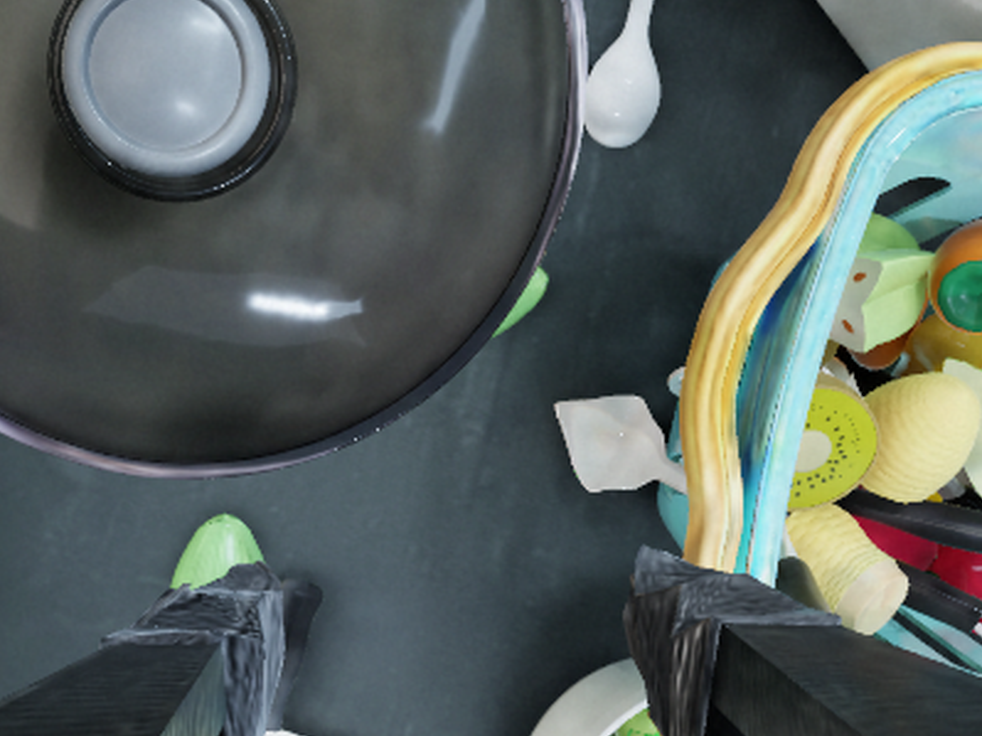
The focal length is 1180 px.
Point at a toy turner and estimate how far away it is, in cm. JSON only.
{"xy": [601, 434], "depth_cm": 43.2}
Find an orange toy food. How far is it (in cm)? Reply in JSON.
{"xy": [963, 291], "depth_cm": 36.4}
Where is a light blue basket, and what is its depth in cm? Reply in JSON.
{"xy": [742, 441], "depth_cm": 32.0}
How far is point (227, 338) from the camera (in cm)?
17.5
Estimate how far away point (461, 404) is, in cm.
42.5
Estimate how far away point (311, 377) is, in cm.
18.0
